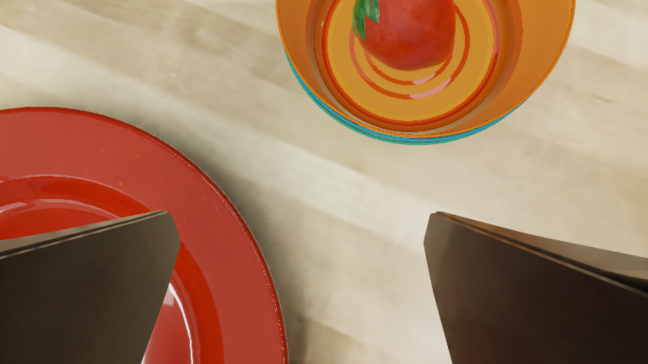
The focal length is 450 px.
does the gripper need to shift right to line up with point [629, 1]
Yes.
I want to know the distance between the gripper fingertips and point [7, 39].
I estimate 9.9 inches.
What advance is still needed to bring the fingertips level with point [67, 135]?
Looks like 4.2 inches.
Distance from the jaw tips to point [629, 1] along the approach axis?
About 6.5 inches, forward only.
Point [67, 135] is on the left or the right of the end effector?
That's left.
